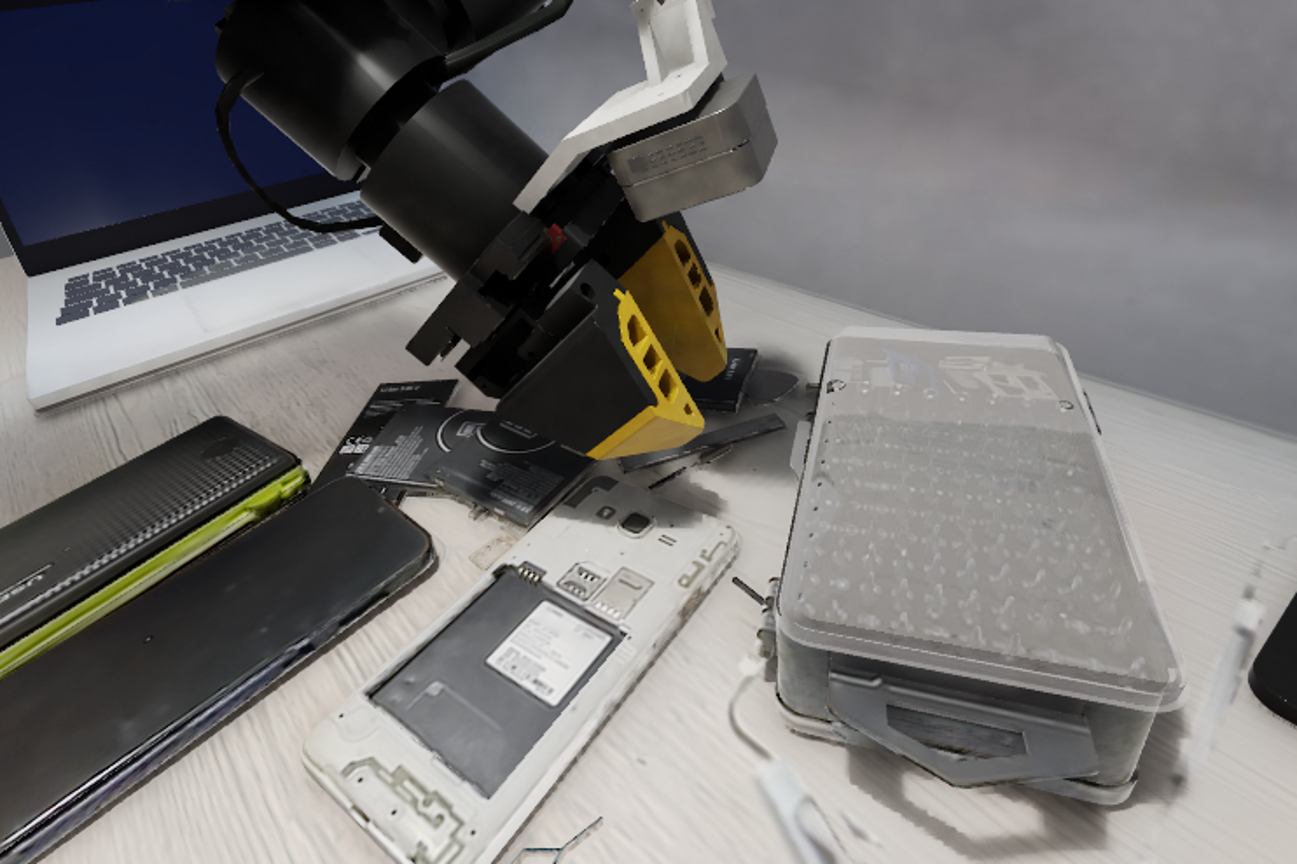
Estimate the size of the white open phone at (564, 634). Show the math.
Actual size ≈ 14.5 cm
Endpoints: (365, 833), (690, 509)
Size in the image = √((690 - 365)² + (833 - 509)²) = 459 px
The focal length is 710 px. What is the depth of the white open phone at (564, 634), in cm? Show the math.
Depth = focal length · actual size / size in the image = 710 · 14.5 / 459 = 22.4 cm
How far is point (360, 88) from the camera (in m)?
0.222
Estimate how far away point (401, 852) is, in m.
0.184
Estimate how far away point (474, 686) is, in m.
0.229
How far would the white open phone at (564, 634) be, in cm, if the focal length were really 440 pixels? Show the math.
Depth = focal length · actual size / size in the image = 440 · 14.5 / 459 = 13.9 cm
